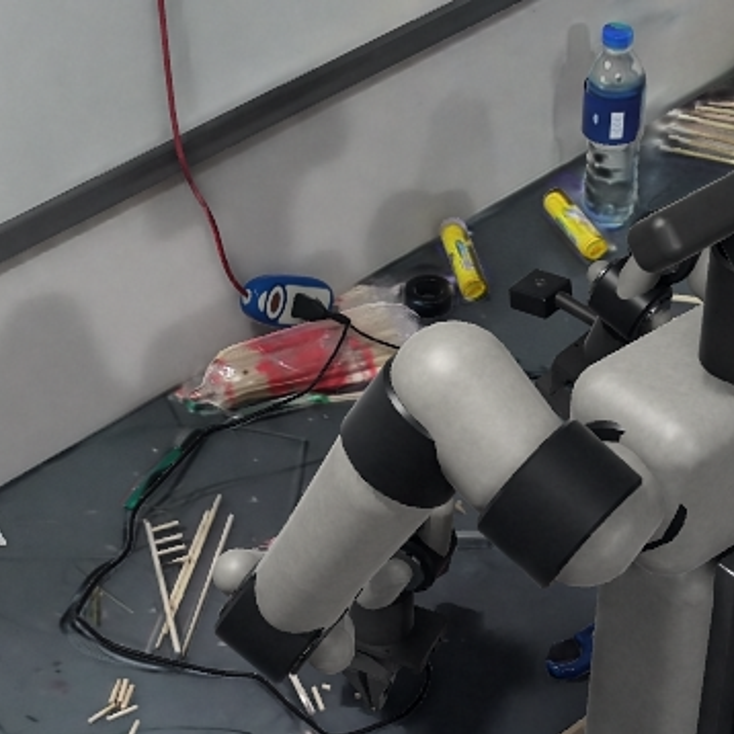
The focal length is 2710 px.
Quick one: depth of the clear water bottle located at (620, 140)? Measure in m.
2.82 m.
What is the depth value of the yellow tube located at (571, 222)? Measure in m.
2.86 m.
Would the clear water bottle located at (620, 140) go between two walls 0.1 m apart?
Yes.
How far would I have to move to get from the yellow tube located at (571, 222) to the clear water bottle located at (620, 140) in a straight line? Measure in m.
0.10 m.
